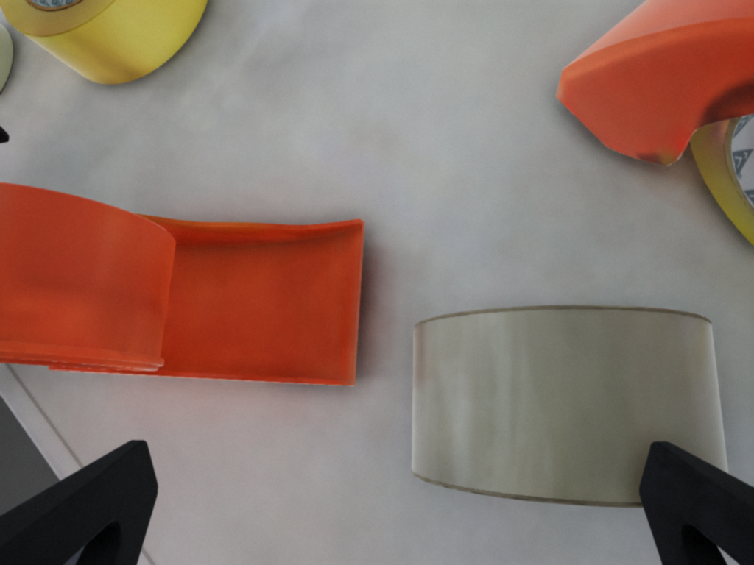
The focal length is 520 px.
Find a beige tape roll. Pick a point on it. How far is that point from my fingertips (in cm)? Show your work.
Where the fingertips would meet: pixel (396, 464), depth ≈ 10.6 cm
Beige tape roll: pixel (525, 388), depth ≈ 12.5 cm
Ahead = object depth - fingertip depth = 12.5 - 10.6 = 1.9 cm
Right of the fingertips ≈ 3.1 cm
Down from the fingertips ≈ -1.1 cm
Distance = √(ahead² + right² + down²) = √(1.9² + 3.1² + (-1.1)²) = 3.8 cm
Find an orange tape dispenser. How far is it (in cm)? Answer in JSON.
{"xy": [146, 288], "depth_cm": 15.8}
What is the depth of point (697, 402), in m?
0.126
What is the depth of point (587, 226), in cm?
21.3
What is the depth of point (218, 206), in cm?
27.2
